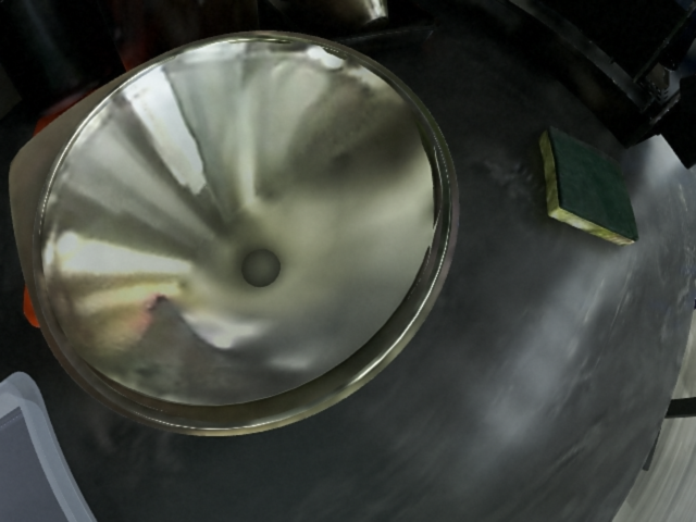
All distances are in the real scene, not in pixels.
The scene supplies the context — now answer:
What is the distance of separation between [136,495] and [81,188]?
134 mm

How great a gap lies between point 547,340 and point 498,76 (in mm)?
214

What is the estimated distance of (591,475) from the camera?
0.115 meters

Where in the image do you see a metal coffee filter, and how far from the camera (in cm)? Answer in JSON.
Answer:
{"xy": [157, 203], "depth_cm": 9.0}

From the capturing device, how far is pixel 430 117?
7.1cm

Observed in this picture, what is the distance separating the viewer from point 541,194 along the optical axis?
17.5 cm

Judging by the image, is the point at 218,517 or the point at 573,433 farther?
the point at 573,433

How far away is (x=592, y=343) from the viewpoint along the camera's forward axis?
14.3 cm

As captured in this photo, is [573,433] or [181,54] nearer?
[181,54]

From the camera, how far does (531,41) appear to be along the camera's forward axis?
8.89 inches

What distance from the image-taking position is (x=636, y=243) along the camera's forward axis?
175 millimetres

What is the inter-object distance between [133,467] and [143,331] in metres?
0.097

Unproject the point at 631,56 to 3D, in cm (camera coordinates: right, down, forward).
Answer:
(22.4, -16.2, 14.1)

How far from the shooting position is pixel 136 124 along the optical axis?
76 millimetres

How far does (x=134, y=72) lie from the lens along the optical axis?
0.228ft

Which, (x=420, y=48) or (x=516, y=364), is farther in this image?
(x=420, y=48)

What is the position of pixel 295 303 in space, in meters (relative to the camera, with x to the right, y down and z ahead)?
(-0.015, 0.013, 0.092)

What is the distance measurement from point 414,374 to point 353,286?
7.6cm
